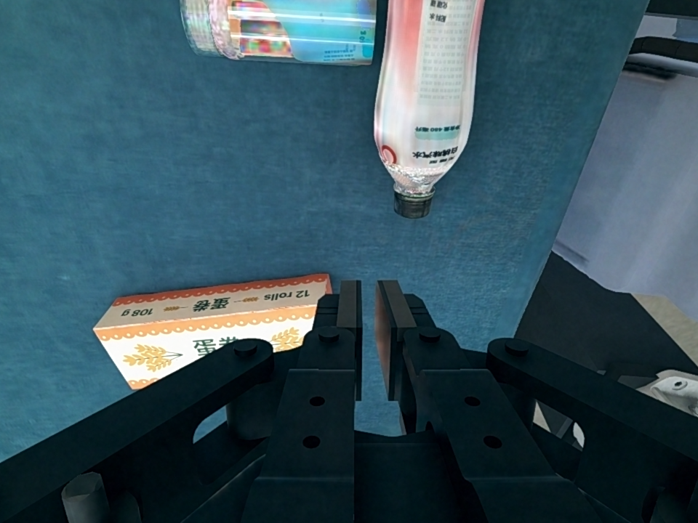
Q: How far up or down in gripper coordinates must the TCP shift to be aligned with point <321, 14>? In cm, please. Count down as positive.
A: -12.1
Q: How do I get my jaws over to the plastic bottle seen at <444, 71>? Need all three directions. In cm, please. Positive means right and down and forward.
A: 5.3, -9.0, 15.1
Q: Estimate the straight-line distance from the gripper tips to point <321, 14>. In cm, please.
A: 19.7
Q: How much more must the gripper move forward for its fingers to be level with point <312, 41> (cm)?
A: 16.0
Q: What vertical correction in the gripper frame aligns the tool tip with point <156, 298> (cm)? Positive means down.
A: 10.7
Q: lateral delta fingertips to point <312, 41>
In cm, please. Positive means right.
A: -2.8
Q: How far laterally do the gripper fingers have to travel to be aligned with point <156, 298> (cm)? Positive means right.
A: -19.8
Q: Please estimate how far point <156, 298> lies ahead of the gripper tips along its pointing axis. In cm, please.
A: 26.1
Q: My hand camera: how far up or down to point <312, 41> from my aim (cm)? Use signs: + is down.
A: -10.8
